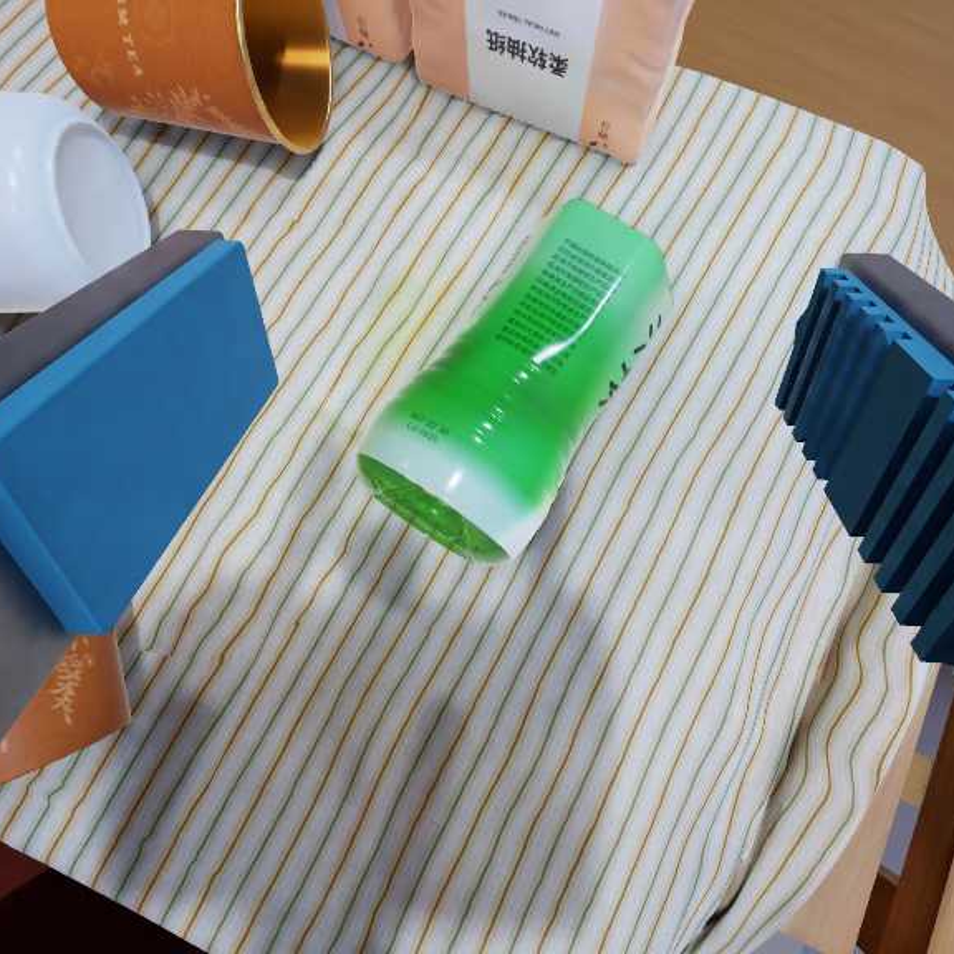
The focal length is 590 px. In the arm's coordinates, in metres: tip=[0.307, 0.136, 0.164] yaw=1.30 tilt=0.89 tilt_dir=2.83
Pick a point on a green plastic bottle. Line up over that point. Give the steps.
Green plastic bottle: at (507, 375)
Spot straight below the gripper: (508, 472)
Error right in the image: about -0.002 m
Error up in the image: about 0.031 m
Image right, in the arm's axes = (cos(yaw), sin(yaw)) = (cos(1.30), sin(1.30)) = (0.267, 0.964)
Image up, in the arm's axes = (-sin(yaw), cos(yaw)) = (-0.964, 0.267)
Move = error right * image right + error up * image up = -0.002 * (0.267, 0.964) + 0.031 * (-0.964, 0.267) = (-0.030, 0.006) m
New position = tip + move = (0.307, 0.136) + (-0.030, 0.006) = (0.277, 0.142) m
Length of the move = sqrt((-0.030)^2 + 0.006^2) = 0.031 m
Lined up to begin with (within 0.02 m)? 0.031 >= 0.02, so no
